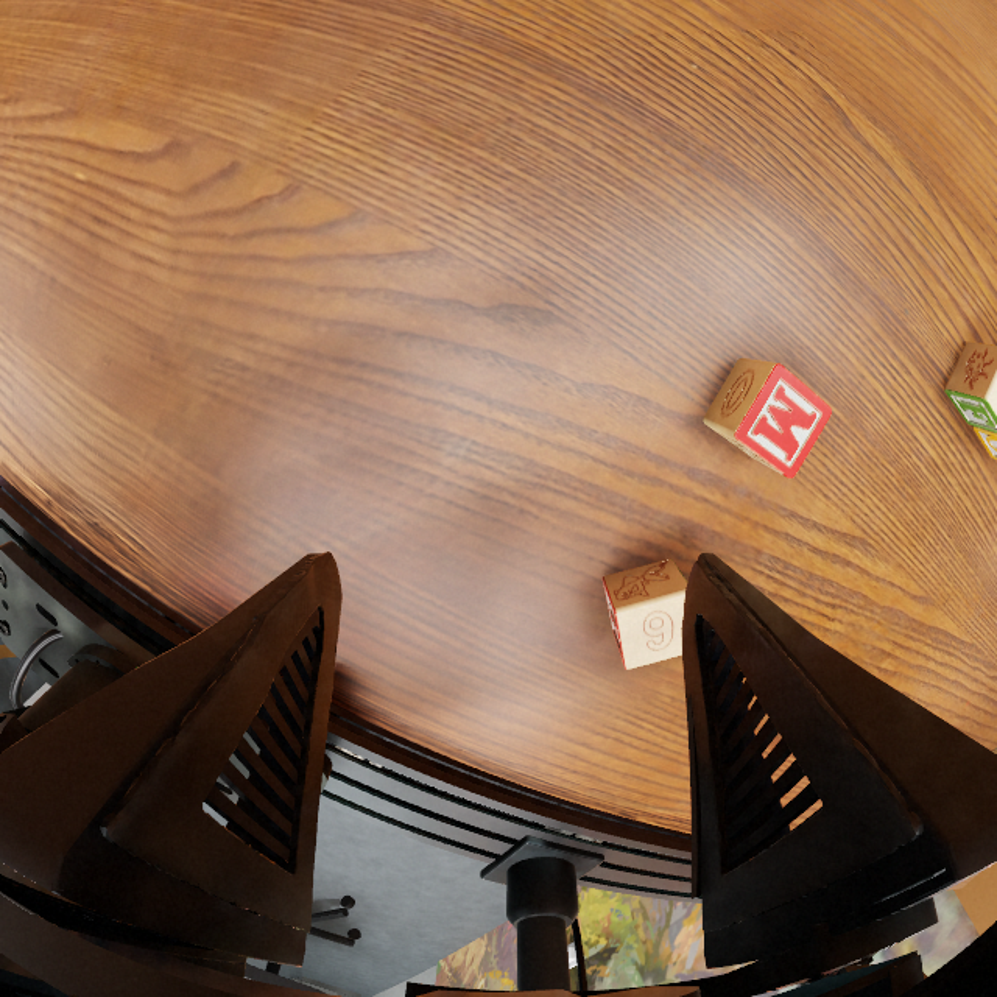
The lateral correction needed for the block near column 642, row 614 is to the right.
Lining my fingers up with the alphabet block near column 771, row 396 takes a sideways move of 9 cm to the right.
Lining my fingers up with point column 382, row 366 takes a sideways move of 5 cm to the left.
Taken left-right from the claw, point column 935, row 577 is located 23 cm to the right.
